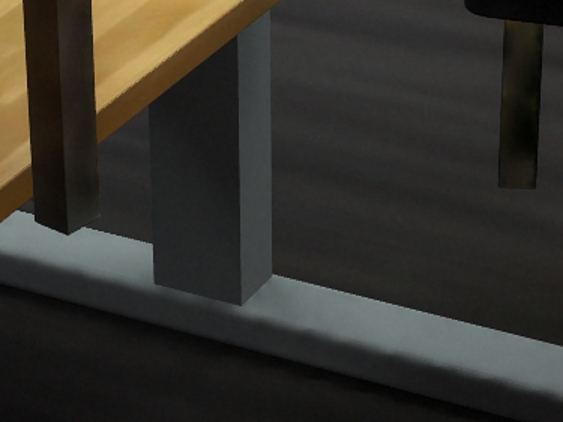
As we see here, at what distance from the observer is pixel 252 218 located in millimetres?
2346

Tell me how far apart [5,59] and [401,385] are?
1.139 metres

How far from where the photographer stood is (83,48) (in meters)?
1.035

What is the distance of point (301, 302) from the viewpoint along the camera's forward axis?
93.28 inches

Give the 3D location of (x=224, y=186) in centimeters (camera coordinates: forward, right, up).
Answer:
(231.4, -5.0, 2.1)

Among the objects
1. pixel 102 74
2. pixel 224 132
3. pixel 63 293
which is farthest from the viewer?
pixel 63 293

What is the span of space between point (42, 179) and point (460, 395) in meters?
1.259

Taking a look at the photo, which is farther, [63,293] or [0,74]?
[63,293]

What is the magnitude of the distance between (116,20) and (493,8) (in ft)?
0.603

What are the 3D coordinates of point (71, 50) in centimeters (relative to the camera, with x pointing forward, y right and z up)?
(102.9, -8.2, 6.3)

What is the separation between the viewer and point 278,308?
2.360 meters

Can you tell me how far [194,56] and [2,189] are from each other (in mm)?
174

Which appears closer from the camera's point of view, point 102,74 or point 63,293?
point 102,74

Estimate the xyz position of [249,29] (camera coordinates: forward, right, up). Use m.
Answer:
(2.257, -0.027, 0.156)

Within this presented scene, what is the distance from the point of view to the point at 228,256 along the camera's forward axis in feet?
7.696

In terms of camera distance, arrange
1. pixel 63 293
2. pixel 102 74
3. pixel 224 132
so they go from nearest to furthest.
pixel 102 74
pixel 224 132
pixel 63 293

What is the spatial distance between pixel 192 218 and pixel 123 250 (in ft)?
0.435

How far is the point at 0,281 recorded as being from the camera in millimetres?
2473

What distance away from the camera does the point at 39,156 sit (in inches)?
41.52

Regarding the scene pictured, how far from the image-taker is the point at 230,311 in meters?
2.362

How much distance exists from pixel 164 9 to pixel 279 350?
3.655ft

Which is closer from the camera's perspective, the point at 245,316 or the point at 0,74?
the point at 0,74

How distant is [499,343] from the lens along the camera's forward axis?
7.567ft
